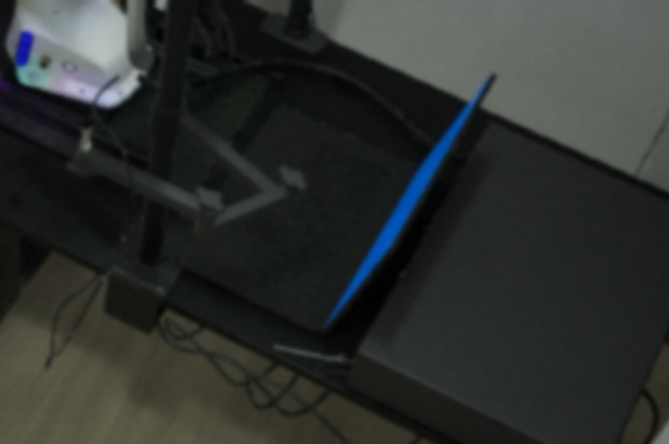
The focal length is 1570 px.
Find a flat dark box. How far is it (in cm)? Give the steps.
Pixel: (528, 254)
Edge pixels: (418, 247), (653, 365)
Size in pixels = √((653 - 418)² + (365 - 247)²) = 263 px
Physical size ≈ 35.4 cm
Distance = focal length · physical size / size in pixels = 1570 · 35.4 / 263 = 211.3 cm
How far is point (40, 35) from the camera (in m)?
2.296
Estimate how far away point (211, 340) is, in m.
3.170
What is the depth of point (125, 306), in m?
2.283
